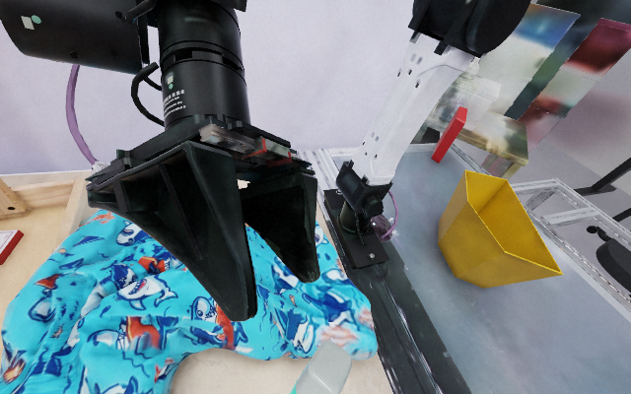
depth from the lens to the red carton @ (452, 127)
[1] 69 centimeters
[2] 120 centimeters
1
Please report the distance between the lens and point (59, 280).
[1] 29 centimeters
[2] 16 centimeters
1
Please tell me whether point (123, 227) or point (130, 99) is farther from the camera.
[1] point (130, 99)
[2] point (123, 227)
1
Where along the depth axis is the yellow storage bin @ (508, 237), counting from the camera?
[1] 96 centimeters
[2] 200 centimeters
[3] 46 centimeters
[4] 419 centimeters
3
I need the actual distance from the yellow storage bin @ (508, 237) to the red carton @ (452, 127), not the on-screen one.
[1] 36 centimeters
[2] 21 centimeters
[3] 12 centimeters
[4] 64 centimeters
1
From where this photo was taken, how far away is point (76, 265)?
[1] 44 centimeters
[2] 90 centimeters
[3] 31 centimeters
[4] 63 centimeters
3
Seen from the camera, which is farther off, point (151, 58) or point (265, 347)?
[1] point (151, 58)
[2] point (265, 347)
1
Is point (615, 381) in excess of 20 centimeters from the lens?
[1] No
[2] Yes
2
